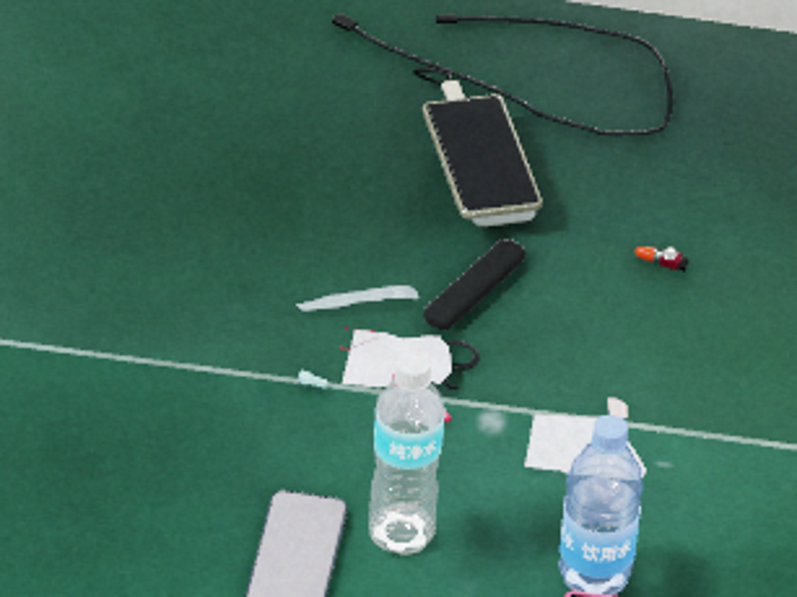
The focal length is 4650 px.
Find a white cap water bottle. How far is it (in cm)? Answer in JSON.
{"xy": [411, 416], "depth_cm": 415.0}
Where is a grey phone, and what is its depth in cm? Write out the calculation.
Pixel: (284, 574)
Edges: (259, 546), (334, 564)
Apparent size = sqrt((334 - 259)**2 + (564 - 546)**2) = 77 px
Real size ~ 7.2 cm
Depth = focal length * real size / apparent size = 4650 * 7.2 / 77 = 434.8 cm
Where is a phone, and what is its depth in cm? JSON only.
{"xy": [476, 146], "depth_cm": 462.3}
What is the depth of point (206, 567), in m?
4.233
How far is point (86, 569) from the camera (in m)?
4.214
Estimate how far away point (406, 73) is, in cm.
475.7
